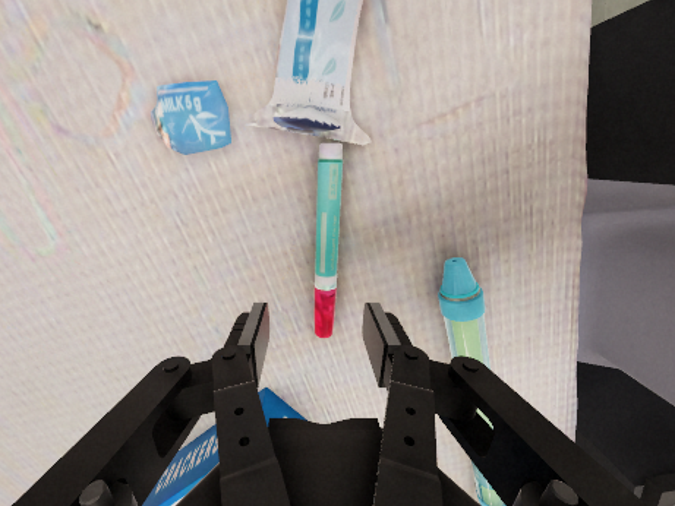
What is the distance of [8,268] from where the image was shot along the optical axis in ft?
0.642

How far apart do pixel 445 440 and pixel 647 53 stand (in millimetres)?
390

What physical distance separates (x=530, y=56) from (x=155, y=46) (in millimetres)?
231

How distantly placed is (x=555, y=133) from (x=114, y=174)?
306mm

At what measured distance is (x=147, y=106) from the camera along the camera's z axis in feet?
0.589

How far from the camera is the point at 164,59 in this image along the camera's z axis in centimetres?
17.4

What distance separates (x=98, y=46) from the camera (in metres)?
0.168

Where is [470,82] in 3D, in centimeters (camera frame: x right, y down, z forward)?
(8.1, -10.6, 20.2)

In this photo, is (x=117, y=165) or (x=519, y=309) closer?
(x=117, y=165)

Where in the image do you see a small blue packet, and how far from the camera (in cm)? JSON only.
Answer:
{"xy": [186, 132], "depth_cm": 17.8}

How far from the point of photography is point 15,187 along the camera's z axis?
18.1cm

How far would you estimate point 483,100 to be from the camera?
0.677ft

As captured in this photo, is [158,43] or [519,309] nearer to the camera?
[158,43]

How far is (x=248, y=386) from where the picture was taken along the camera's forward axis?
0.076m

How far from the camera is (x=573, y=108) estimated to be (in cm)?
21.5

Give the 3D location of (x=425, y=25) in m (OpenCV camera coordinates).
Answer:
(0.048, -0.133, 0.189)

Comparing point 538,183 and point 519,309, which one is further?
point 519,309

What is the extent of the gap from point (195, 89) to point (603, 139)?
37.9 cm
